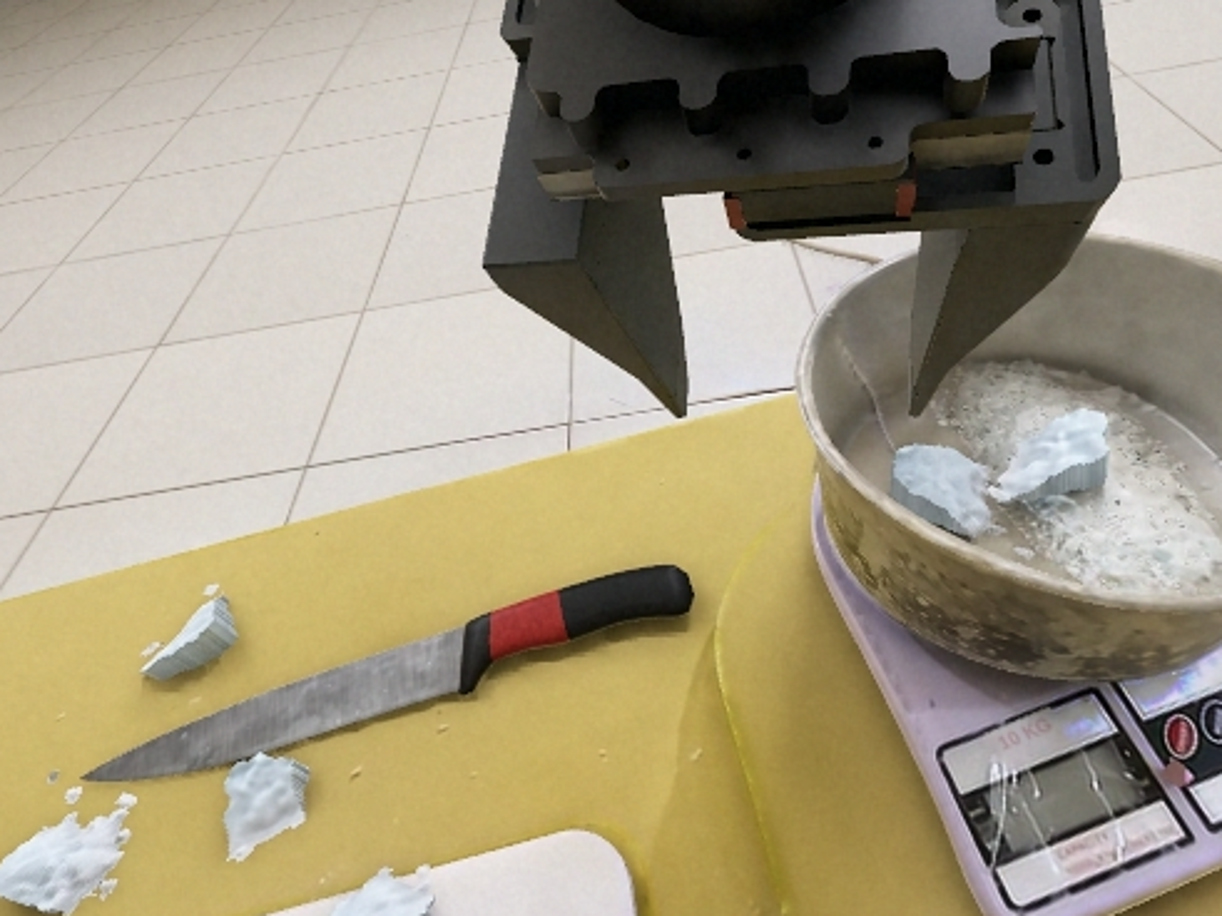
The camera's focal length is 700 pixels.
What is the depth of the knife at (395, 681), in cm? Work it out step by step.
Physical size ≈ 27.9 cm
Edge pixels: (117, 781), (689, 578)
Size in the image = √((689 − 117)² + (781 − 578)²) = 607 px
Depth = focal length × physical size ÷ size in the image = 700 × 27.9 ÷ 607 = 32.2 cm
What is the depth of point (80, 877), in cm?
29.6
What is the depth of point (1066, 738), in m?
0.263
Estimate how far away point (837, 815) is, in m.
0.277
